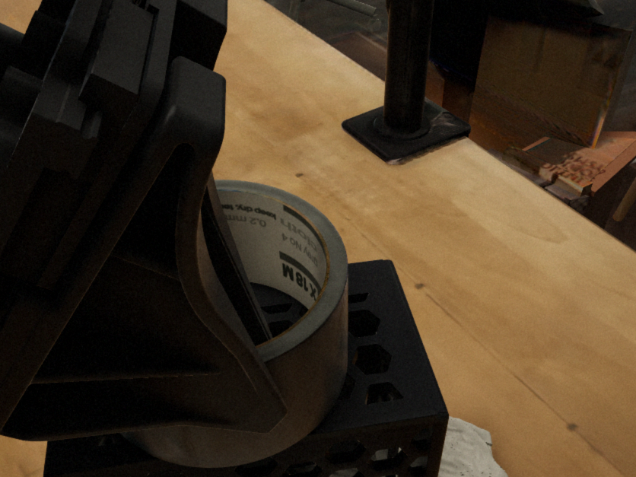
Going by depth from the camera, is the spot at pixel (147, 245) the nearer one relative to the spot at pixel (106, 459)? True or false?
true
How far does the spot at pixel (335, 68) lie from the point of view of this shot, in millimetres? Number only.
719
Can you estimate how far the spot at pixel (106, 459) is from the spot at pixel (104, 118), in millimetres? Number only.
150
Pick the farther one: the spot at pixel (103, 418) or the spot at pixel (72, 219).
spot at pixel (103, 418)
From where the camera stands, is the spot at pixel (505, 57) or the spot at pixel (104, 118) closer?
spot at pixel (104, 118)
